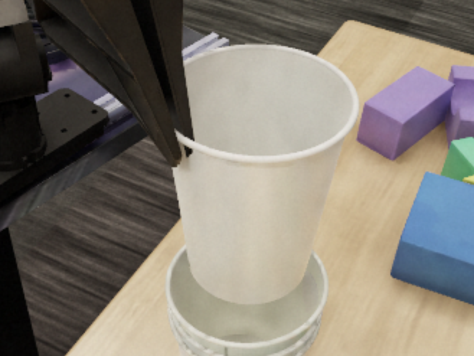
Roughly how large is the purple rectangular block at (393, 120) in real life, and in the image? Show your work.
Physical size ≈ 8.7 cm
Endpoints: (363, 144), (445, 79)
Size in the image = √((445 − 363)² + (144 − 79)²) = 105 px
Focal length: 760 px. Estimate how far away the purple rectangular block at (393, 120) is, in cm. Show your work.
Distance from the camera = focal length × physical size / size in the image = 760 × 8.7 / 105 = 63.0 cm
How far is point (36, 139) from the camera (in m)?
0.691
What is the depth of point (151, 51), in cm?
27.1
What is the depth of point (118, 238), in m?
1.875
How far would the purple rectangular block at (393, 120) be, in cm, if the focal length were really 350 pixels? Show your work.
Distance from the camera = focal length × physical size / size in the image = 350 × 8.7 / 105 = 29.0 cm
